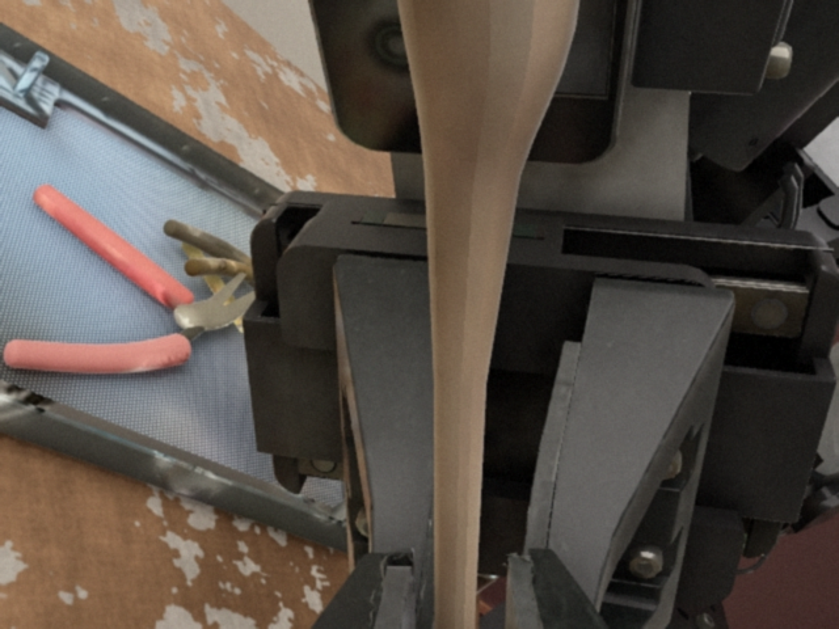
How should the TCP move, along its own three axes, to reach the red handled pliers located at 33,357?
left by 182mm / down by 120mm / forward by 249mm

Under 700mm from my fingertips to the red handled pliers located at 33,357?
yes

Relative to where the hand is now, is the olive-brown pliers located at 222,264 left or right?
left

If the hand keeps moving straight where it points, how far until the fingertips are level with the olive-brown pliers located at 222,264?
387mm

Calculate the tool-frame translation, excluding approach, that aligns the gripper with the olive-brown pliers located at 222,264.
left by 136mm / down by 138mm

